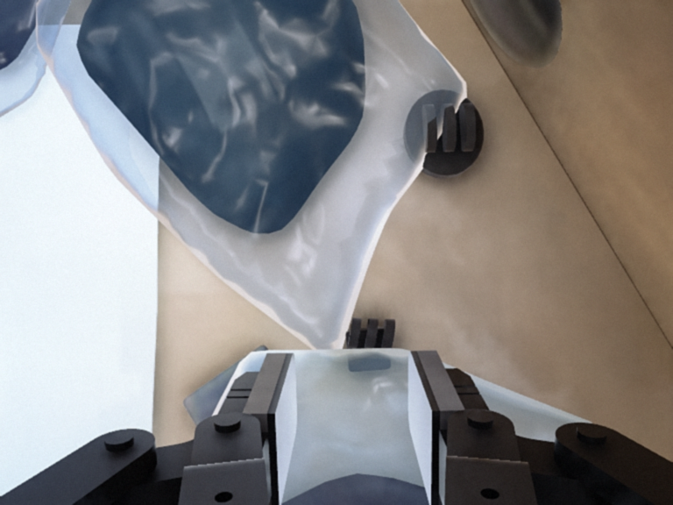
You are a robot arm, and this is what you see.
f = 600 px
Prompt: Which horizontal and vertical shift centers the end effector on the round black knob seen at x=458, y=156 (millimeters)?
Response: right: 35 millimeters, up: 58 millimeters

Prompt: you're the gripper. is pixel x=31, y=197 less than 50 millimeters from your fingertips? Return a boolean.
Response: false

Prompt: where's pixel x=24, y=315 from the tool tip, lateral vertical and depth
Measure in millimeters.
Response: left: 111 millimeters, up: 5 millimeters, forward: 53 millimeters

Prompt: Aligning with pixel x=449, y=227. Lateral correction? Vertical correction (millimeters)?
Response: right: 34 millimeters, up: 34 millimeters

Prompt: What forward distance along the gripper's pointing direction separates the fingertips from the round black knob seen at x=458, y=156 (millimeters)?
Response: 55 millimeters

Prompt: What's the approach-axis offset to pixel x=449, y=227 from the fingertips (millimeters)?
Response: 61 millimeters

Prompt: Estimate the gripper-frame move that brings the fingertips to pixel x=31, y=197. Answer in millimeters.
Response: left: 108 millimeters, up: 44 millimeters, forward: 60 millimeters

